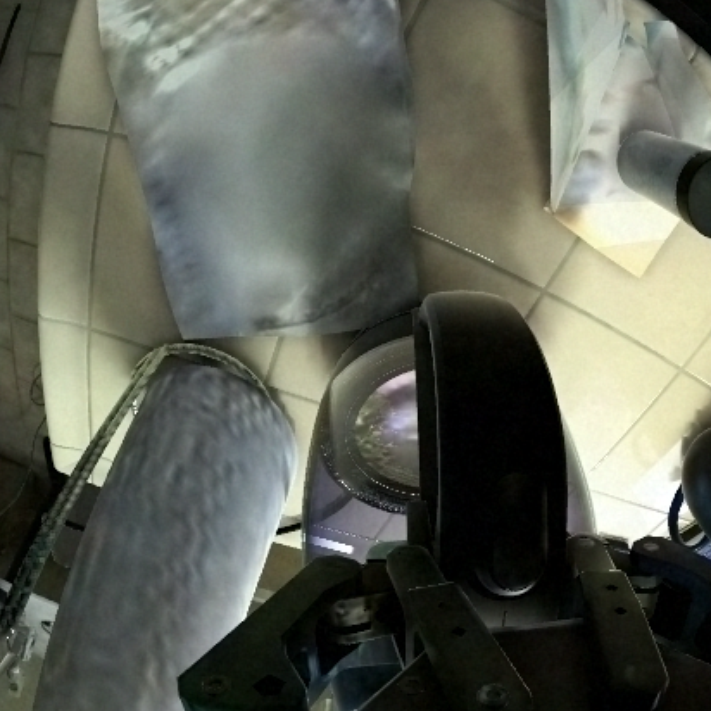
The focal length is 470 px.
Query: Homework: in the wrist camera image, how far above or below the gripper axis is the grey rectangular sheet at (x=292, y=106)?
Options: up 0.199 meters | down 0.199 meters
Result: up 0.199 meters
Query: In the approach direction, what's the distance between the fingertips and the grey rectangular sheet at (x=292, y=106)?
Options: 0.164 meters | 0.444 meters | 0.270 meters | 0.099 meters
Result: 0.099 meters
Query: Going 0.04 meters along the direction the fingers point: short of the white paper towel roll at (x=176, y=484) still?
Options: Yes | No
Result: Yes
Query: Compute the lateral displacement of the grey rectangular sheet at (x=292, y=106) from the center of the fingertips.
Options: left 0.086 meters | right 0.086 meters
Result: left 0.086 meters
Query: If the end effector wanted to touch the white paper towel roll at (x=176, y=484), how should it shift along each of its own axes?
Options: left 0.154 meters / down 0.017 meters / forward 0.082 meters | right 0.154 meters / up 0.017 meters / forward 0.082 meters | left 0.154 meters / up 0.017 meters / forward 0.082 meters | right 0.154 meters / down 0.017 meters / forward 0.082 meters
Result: left 0.154 meters / down 0.017 meters / forward 0.082 meters
